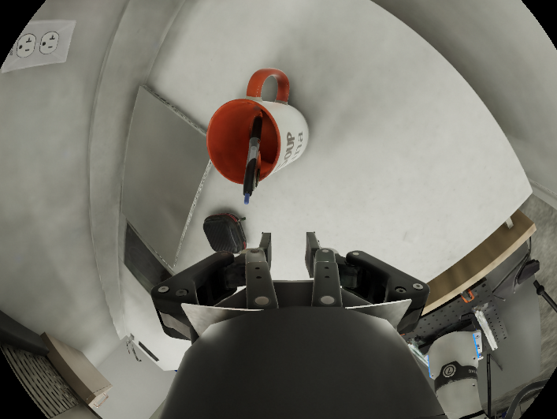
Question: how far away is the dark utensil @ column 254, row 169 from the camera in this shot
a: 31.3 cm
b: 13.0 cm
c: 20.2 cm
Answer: c

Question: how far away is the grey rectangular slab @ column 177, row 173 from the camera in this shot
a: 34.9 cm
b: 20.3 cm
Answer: a

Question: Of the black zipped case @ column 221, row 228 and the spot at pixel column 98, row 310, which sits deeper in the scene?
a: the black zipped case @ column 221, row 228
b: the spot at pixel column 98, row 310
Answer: b

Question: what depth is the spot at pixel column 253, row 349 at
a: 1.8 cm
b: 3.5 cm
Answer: b

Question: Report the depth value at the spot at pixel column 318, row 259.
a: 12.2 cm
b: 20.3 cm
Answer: a

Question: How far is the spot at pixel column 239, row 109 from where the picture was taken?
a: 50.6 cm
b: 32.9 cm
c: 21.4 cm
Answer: c

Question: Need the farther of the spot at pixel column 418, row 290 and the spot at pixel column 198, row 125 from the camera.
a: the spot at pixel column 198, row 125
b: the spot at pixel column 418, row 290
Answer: a

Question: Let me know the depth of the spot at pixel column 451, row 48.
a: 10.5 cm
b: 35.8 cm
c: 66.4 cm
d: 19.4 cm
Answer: d

